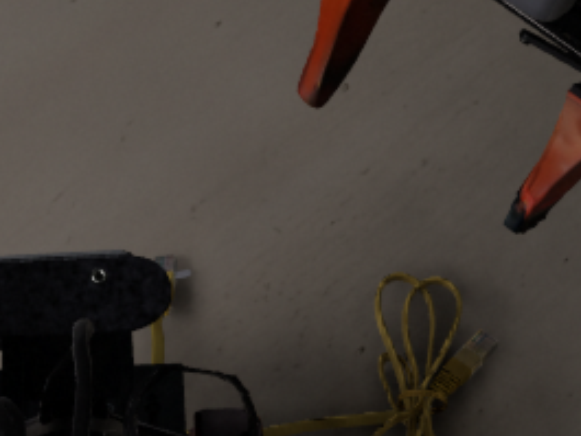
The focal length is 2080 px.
**Question:** Roughly how far is the point at (145,290) from the yellow ethernet cable at (413,410) in the actual scene?
**Answer:** 247 millimetres

**Question:** How far away from the viewer does the point at (145,290) sit?
**Answer:** 704 millimetres

**Question:** How far off is the point at (547,351) from whoever took this picture?
**Answer:** 957 millimetres

**Question:** What's the length of the vector from the point at (165,171) to the point at (161,42)?
**Answer:** 80 millimetres

**Question:** Of the point at (161,42) and the yellow ethernet cable at (413,410), which sits deeper in the scene?
**Answer:** the point at (161,42)

**Question:** So how far away from us is the point at (165,171) in this picture?
**Answer:** 1033 millimetres

**Question:** distance the point at (376,347) and the point at (283,312)
**Answer:** 48 millimetres

